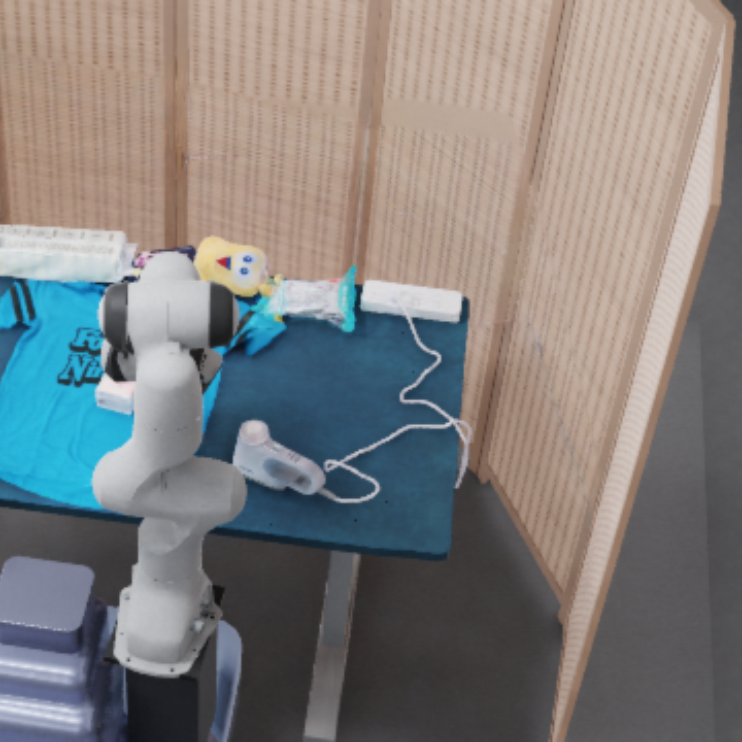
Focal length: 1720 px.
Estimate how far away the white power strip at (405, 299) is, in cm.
356.0
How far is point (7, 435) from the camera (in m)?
3.404
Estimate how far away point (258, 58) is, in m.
4.086
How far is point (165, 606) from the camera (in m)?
2.985
